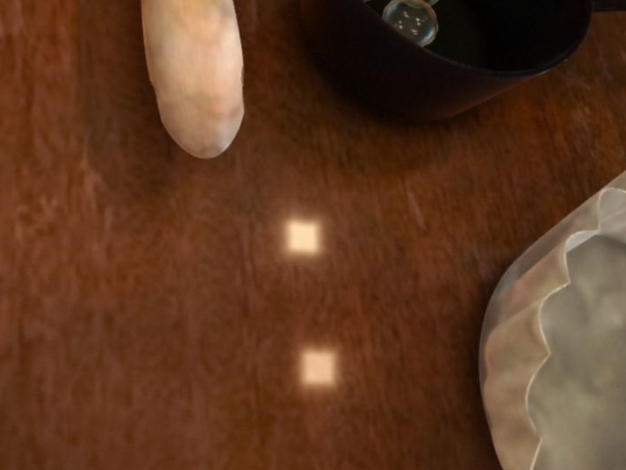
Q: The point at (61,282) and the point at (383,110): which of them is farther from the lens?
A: the point at (383,110)
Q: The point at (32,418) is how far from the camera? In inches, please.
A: 5.1 inches
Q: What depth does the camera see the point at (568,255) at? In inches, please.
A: 7.8 inches
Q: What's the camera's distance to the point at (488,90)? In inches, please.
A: 6.7 inches
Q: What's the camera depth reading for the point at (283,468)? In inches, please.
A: 5.8 inches
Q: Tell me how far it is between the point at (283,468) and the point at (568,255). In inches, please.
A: 4.6 inches
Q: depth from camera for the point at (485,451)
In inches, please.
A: 6.6 inches
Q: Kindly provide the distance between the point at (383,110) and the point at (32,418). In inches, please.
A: 5.2 inches
